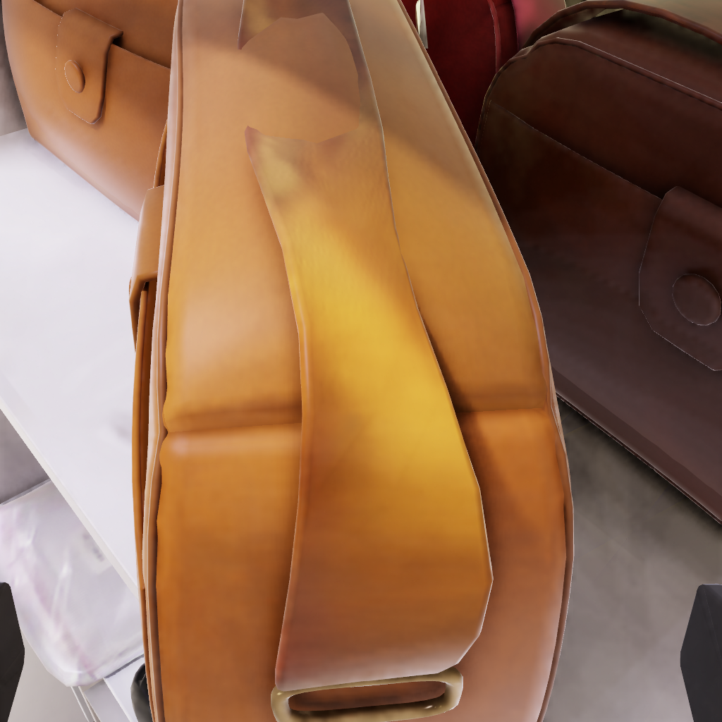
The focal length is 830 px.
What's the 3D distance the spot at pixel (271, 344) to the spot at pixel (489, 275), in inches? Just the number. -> 1.7
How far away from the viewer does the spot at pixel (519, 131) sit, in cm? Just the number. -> 32.0
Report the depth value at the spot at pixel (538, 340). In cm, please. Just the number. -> 15.1
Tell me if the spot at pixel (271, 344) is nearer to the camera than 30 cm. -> Yes
